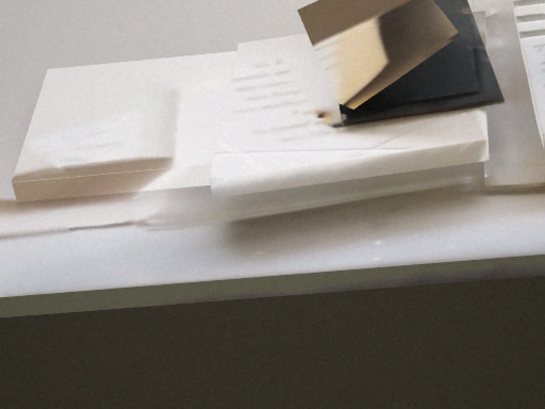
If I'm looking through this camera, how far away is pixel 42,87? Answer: 1.69 m.
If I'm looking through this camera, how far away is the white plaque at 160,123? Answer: 1.62 m.
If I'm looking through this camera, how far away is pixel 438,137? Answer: 1.51 m.
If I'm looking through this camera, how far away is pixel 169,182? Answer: 1.57 m.
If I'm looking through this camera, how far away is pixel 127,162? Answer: 1.58 m.
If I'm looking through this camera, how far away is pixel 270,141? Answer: 1.54 m.
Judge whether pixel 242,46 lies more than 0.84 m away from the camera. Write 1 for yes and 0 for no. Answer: 1
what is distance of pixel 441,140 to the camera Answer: 1.50 m.
